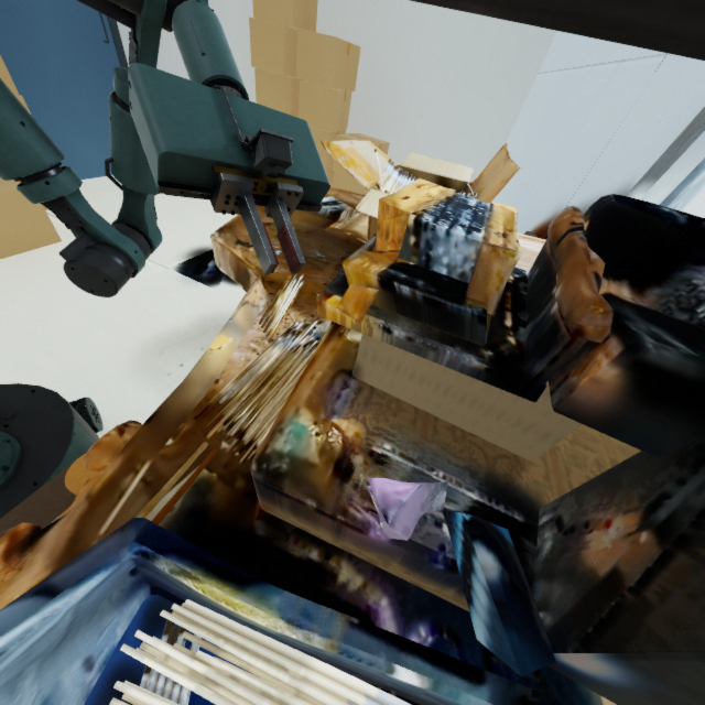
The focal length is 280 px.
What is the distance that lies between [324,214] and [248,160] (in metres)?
0.663

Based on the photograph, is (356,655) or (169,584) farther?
(169,584)

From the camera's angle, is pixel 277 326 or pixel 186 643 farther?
pixel 277 326

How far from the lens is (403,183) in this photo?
63.7 centimetres

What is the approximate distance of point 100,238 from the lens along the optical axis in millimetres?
377

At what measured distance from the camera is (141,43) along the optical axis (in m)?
0.276

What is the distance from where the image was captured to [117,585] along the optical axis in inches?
7.40

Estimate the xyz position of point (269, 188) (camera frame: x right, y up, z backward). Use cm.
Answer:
(-7.7, 15.1, -26.3)

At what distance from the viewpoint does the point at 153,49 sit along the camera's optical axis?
0.283 metres

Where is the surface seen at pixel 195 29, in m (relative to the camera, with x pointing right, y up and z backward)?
(-0.139, 0.286, -0.251)

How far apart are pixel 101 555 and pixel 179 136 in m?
0.288

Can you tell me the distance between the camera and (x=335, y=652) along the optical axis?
171 mm

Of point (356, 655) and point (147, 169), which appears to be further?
point (147, 169)

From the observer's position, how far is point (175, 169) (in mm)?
213

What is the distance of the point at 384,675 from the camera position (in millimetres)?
175

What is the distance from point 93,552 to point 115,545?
14 millimetres

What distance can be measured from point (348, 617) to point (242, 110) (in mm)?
402

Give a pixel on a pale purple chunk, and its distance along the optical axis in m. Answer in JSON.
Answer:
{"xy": [414, 497], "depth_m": 0.199}
